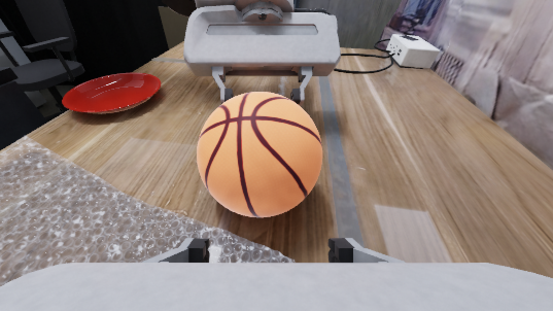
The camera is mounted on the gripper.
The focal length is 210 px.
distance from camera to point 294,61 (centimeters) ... 26.2
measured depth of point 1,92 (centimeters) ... 38.6
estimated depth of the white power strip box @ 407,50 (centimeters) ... 53.9
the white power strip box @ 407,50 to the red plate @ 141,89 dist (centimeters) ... 62.4
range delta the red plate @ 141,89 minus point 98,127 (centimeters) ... 9.5
